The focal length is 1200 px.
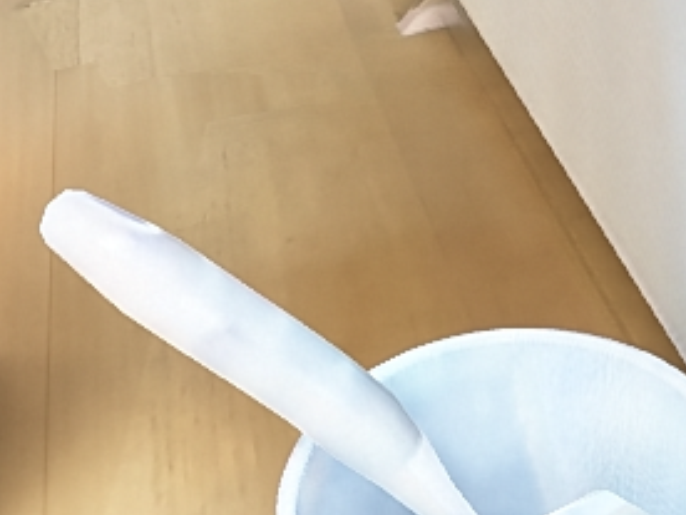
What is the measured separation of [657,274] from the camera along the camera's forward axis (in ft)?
1.33

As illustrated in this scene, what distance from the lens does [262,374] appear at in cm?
32.3

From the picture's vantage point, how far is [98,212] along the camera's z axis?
304 mm

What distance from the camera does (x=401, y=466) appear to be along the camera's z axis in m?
0.34

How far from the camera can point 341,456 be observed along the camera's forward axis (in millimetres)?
338

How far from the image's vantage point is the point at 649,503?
1.240ft

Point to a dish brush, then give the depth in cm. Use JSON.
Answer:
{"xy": [147, 272], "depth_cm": 30.5}

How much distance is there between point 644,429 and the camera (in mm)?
364
